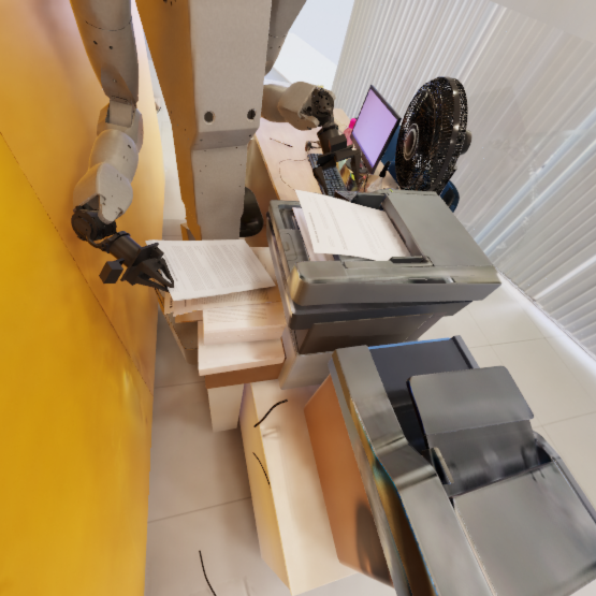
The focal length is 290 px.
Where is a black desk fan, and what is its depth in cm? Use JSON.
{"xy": [431, 116], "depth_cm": 118.5}
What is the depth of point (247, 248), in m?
0.898
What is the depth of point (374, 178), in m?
1.686
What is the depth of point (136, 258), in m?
0.624
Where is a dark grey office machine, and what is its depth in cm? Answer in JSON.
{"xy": [429, 228], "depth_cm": 70.5}
